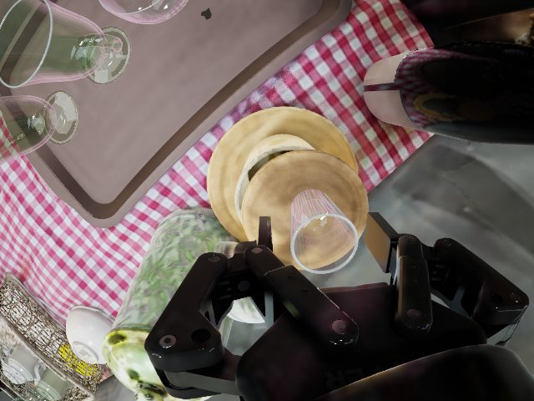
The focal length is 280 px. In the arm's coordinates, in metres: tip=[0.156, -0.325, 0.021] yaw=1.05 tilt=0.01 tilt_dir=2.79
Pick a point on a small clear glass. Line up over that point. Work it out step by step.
Small clear glass: at (324, 234)
Where the gripper would land: (313, 212)
Offset right in the picture ≈ 0.007 m
Offset up in the picture ≈ -0.014 m
Picture right, in the arm's axes = (cos(yaw), sin(yaw)) = (cos(1.05), sin(1.05)) = (0.498, 0.867)
Picture up, in the arm's axes = (-sin(yaw), cos(yaw)) = (-0.867, 0.498)
Move = offset right × picture right + offset up × picture up = 0.007 × (0.498, 0.867) + (-0.014) × (-0.867, 0.498) = (0.016, -0.001) m
New position = tip + move = (0.156, -0.325) + (0.016, -0.001) = (0.172, -0.326) m
Length of the move = √(0.016² + (-0.001)²) = 0.016 m
Lined up before moving (within 0.02 m)? 0.016 < 0.02, so yes
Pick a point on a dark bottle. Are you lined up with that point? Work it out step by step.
Dark bottle: at (404, 90)
Where the gripper would land: (313, 212)
Offset right in the picture ≈ 0.075 m
Offset up in the picture ≈ 0.087 m
Picture right, in the arm's axes = (cos(yaw), sin(yaw)) = (cos(1.05), sin(1.05)) = (0.498, 0.867)
Picture up, in the arm's axes = (-sin(yaw), cos(yaw)) = (-0.867, 0.498)
Move = offset right × picture right + offset up × picture up = 0.075 × (0.498, 0.867) + 0.087 × (-0.867, 0.498) = (-0.038, 0.108) m
New position = tip + move = (0.156, -0.325) + (-0.038, 0.108) = (0.118, -0.217) m
Length of the move = √((-0.038)² + 0.108²) = 0.114 m
Lined up (within 0.02 m)? 0.114 ≥ 0.02, so no
